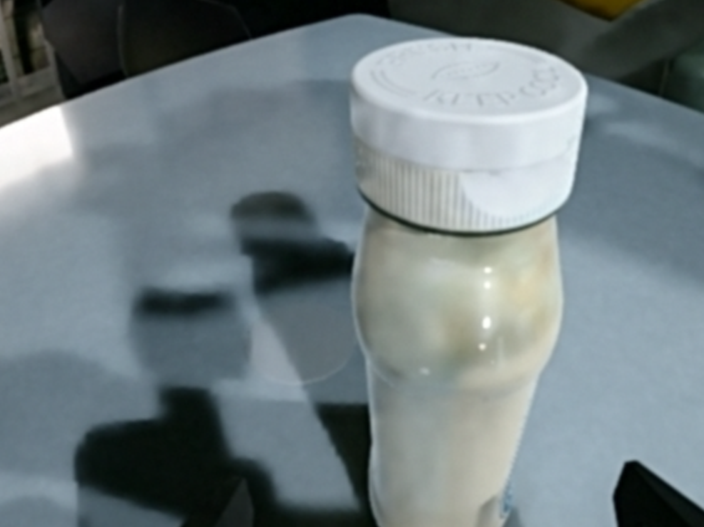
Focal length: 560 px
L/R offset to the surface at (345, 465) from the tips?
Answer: 3 centimetres to the left
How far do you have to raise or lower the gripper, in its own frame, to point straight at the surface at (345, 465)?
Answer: 4 centimetres down
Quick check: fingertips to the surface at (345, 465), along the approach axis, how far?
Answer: ~5 centimetres
